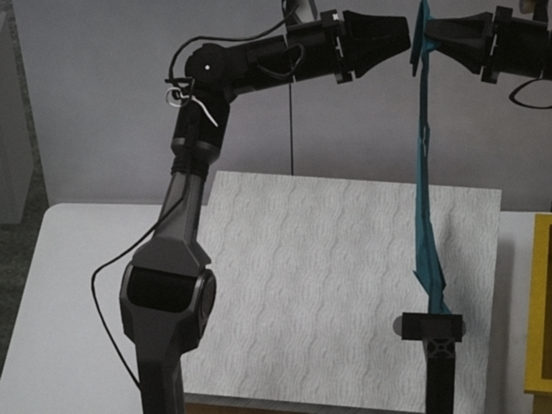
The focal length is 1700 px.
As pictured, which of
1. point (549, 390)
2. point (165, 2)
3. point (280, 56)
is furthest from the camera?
point (165, 2)

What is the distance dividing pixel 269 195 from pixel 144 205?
25.4 cm

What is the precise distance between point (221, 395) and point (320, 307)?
207mm

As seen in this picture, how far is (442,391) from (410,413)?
389 millimetres

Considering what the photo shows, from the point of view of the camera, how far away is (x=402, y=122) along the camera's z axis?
8.369 ft

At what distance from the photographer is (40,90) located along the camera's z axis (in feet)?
8.391

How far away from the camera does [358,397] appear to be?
2.229 m

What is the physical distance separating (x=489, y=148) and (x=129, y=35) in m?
0.567

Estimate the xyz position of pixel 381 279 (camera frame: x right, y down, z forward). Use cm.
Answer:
(14.8, 10.3, 239.2)

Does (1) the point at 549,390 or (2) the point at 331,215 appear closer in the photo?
(1) the point at 549,390

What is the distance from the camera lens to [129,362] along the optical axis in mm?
2439

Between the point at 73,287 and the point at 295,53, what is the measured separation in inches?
30.70

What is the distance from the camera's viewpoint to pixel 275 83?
193.4 centimetres

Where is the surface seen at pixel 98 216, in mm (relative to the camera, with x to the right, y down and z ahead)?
(-279, 15, 2677)

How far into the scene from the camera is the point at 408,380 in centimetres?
224.7

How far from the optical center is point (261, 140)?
259.7 centimetres

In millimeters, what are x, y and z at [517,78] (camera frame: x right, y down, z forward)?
(352, -187, 2478)

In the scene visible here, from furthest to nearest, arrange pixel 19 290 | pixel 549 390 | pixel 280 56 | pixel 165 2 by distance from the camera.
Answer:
pixel 19 290 > pixel 165 2 > pixel 549 390 > pixel 280 56

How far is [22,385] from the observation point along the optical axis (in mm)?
2414

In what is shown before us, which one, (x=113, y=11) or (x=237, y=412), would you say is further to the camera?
(x=113, y=11)

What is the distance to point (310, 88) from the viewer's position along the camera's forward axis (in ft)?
8.267

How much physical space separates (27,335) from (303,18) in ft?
2.466

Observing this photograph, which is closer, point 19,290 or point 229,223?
point 229,223
